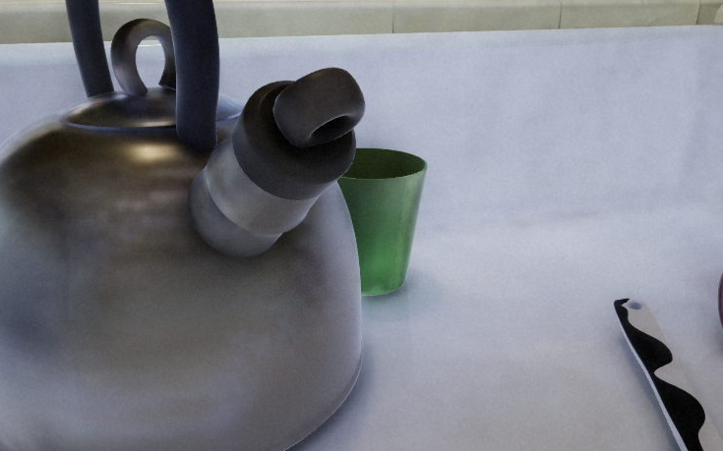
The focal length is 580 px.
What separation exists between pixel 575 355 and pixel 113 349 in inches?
9.45

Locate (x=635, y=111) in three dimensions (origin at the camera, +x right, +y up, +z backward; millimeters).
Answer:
(249, 103, -526)

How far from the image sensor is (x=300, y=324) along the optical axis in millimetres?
235

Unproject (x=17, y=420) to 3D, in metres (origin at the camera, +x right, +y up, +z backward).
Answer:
(-0.131, -0.074, -0.220)

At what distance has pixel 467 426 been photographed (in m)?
0.267

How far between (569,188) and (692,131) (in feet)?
0.459

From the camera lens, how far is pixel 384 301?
377mm

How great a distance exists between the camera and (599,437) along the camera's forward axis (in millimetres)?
262

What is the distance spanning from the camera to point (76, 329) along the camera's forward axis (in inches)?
7.94

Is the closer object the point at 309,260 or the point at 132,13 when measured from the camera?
the point at 309,260

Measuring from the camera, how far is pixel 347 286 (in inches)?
10.41

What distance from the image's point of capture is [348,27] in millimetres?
441

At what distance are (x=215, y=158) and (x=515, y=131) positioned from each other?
353mm

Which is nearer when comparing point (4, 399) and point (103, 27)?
point (4, 399)

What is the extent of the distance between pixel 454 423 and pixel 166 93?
19.8cm

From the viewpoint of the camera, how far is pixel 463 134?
47.2 cm

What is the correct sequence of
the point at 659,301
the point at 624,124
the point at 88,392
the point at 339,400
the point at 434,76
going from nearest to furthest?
the point at 88,392 < the point at 339,400 < the point at 659,301 < the point at 434,76 < the point at 624,124
